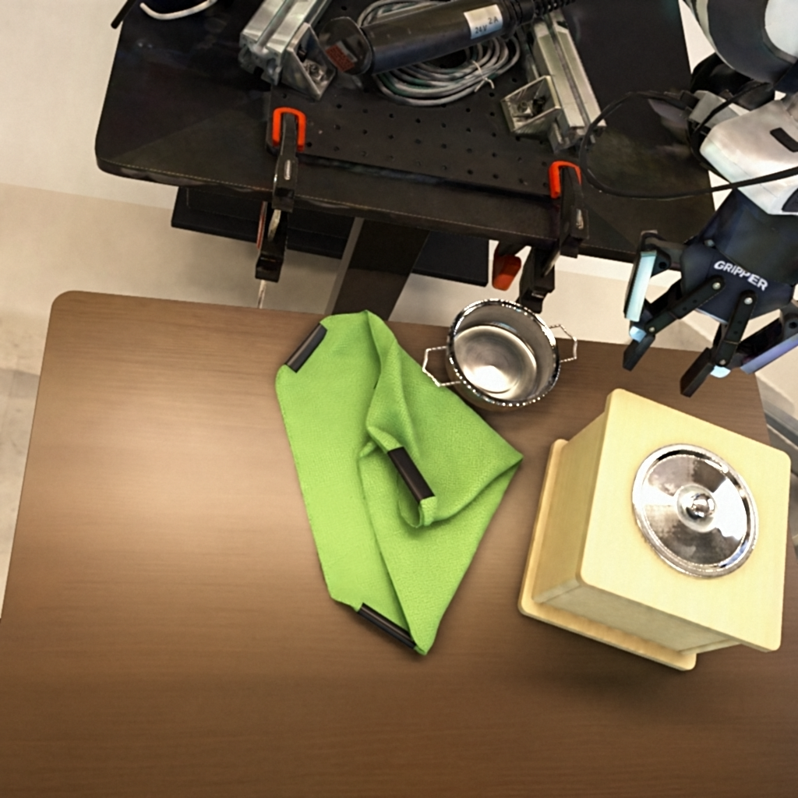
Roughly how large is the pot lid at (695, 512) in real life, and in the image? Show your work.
Real size ≈ 9.7 cm
Edges: (654, 450), (735, 571)
Apparent size = √((735 - 654)² + (571 - 450)²) = 146 px
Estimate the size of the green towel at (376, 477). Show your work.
Real size ≈ 20.9 cm
Edges: (276, 380), (468, 565)
Apparent size = √((468 - 276)² + (565 - 380)²) = 267 px
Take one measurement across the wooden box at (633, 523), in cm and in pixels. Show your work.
Real size ≈ 18.6 cm
Edges: (541, 490), (783, 576)
Apparent size = √((783 - 541)² + (576 - 490)²) = 257 px
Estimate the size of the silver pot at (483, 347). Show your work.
Real size ≈ 9.9 cm
Edges: (448, 330), (554, 383)
Apparent size = √((554 - 448)² + (383 - 330)²) = 119 px
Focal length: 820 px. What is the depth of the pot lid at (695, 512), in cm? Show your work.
Depth = focal length · real size / apparent size = 820 · 9.7 / 146 = 54.5 cm
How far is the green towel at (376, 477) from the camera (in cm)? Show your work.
Depth = focal length · real size / apparent size = 820 · 20.9 / 267 = 64.2 cm
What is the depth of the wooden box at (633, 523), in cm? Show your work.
Depth = focal length · real size / apparent size = 820 · 18.6 / 257 = 59.3 cm
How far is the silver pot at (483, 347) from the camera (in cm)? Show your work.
Depth = focal length · real size / apparent size = 820 · 9.9 / 119 = 68.2 cm
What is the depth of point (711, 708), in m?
0.639
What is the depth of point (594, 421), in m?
0.635
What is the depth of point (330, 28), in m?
0.740
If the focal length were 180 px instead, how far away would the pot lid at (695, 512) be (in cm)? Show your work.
Depth = focal length · real size / apparent size = 180 · 9.7 / 146 = 12.0 cm
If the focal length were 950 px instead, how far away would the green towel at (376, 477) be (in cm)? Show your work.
Depth = focal length · real size / apparent size = 950 · 20.9 / 267 = 74.4 cm
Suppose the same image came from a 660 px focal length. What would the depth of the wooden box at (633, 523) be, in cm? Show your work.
Depth = focal length · real size / apparent size = 660 · 18.6 / 257 = 47.8 cm
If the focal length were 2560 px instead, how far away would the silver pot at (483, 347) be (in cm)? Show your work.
Depth = focal length · real size / apparent size = 2560 · 9.9 / 119 = 213.0 cm
